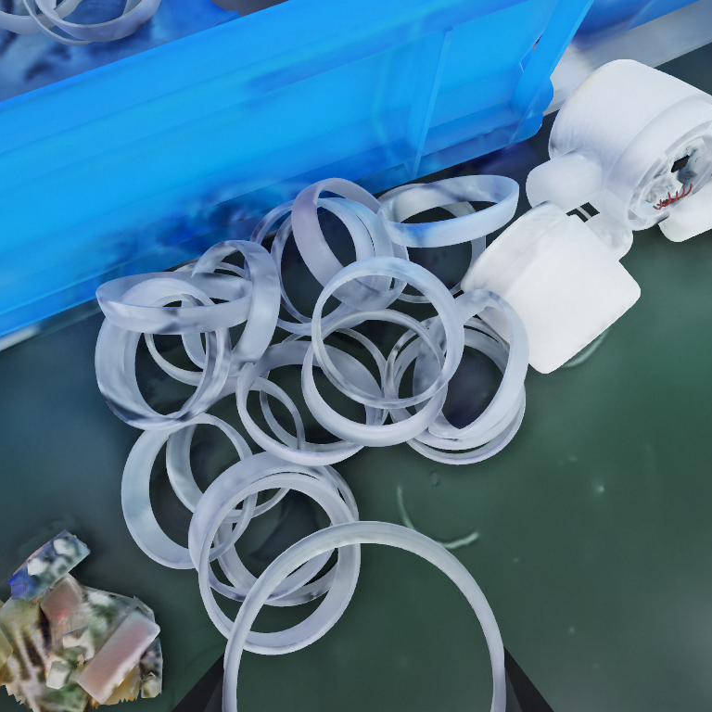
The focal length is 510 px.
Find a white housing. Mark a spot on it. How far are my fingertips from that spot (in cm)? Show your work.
Where the fingertips would meet: pixel (367, 642), depth ≈ 11.8 cm
White housing: pixel (654, 121), depth ≈ 20.2 cm
Forward = object depth - fingertip depth = 20.2 - 11.8 = 8.4 cm
Right of the fingertips ≈ 11.1 cm
Down from the fingertips ≈ -16.0 cm
Straight-line distance = √(forward² + right² + down²) = √(8.4² + 11.1² + (-16.0)²) = 21.2 cm
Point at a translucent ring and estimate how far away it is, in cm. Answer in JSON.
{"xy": [438, 558], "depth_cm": 11.3}
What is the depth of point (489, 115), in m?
0.25
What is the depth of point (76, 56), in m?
0.26
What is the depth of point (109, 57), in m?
0.26
